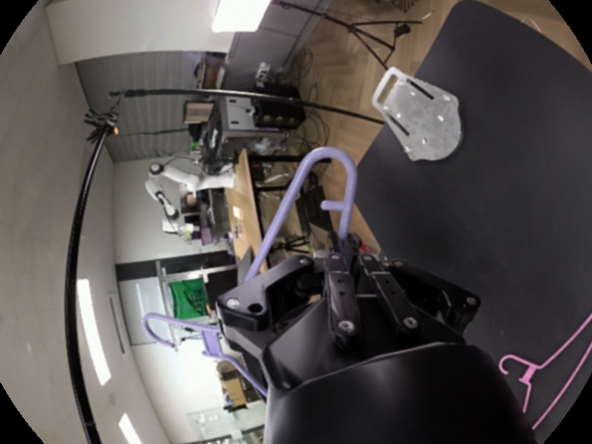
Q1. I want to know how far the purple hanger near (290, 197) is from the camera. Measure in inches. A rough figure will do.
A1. 6 in from the camera.

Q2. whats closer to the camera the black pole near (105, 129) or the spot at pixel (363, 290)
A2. The spot at pixel (363, 290) is closer to the camera.

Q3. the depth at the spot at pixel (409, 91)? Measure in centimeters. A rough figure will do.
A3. Depth: 46 cm.

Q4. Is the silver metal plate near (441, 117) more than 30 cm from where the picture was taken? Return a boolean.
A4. true

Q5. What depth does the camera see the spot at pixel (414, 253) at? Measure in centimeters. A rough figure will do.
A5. 54 cm, roughly.

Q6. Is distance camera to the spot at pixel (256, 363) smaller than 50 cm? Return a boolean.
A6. false

